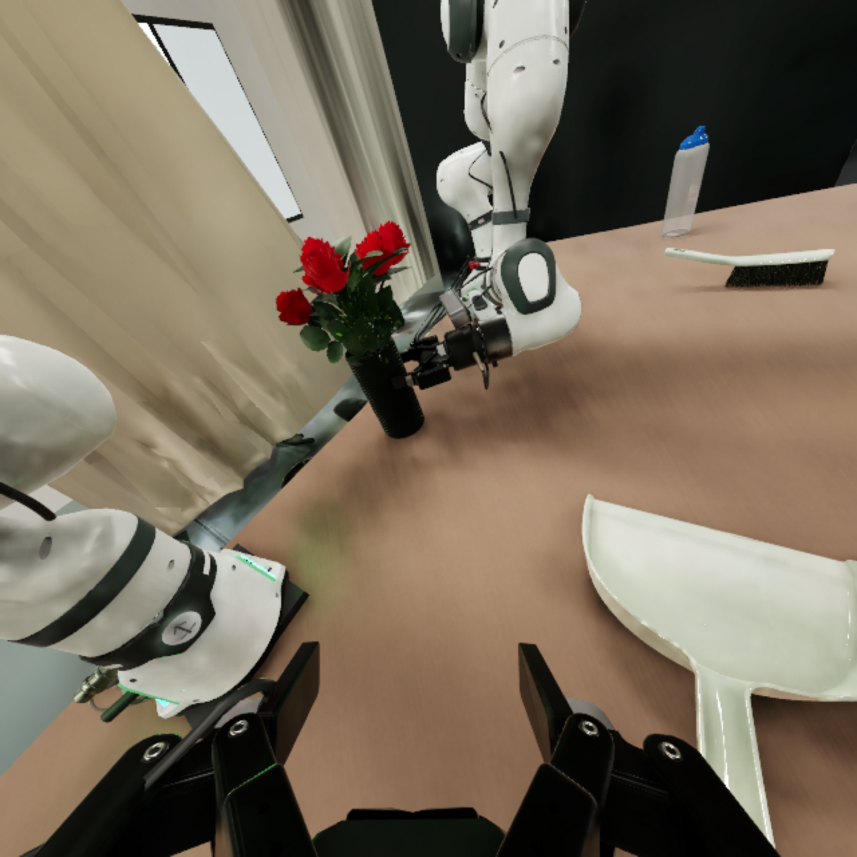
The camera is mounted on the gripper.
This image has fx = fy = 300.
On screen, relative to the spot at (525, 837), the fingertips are higher.
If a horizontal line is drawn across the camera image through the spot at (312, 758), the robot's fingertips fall above it.
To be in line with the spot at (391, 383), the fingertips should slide 2.5 inches left.
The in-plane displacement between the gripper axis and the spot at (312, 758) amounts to 4.4 inches left and 8.6 inches down.
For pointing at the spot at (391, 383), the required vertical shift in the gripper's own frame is up.
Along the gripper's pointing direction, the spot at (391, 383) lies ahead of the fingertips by 15.4 inches.
